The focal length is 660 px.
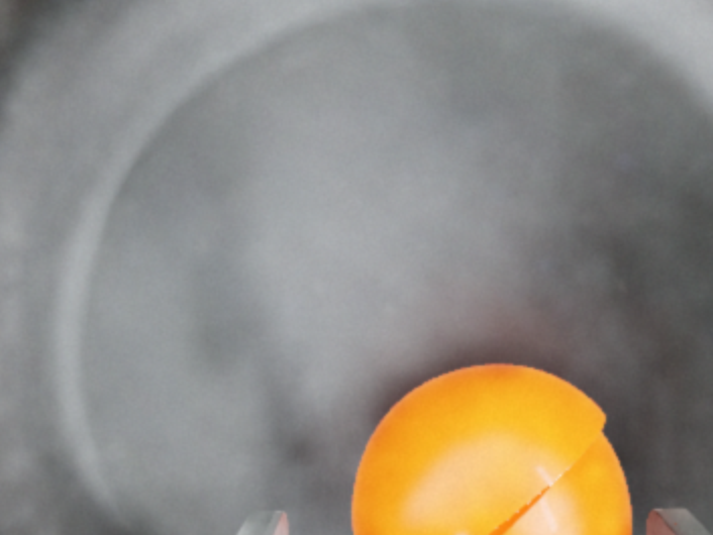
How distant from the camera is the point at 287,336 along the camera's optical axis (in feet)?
0.529

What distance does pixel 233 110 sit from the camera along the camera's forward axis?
0.159 meters

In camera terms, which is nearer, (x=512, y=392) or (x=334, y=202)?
(x=512, y=392)

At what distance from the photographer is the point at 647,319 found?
0.154 meters

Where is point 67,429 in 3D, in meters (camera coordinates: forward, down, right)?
(0.167, 0.040, -0.070)

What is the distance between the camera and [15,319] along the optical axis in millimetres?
162

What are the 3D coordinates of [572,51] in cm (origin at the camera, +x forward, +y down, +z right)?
(15.2, -5.0, 5.0)

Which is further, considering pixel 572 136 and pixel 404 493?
pixel 572 136

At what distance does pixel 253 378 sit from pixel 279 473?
25 mm

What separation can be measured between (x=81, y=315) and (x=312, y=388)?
58 mm

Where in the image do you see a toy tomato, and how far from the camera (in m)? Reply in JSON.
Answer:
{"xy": [534, 503], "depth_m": 0.113}

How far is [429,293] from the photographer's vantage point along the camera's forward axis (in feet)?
0.517

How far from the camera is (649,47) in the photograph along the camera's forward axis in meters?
0.150

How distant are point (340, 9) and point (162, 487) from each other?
12.4 cm

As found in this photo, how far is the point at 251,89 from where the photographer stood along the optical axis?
15.9cm

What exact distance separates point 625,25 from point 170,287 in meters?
0.124

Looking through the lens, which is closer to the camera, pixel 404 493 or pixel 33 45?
pixel 404 493

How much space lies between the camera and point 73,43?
5.94 inches
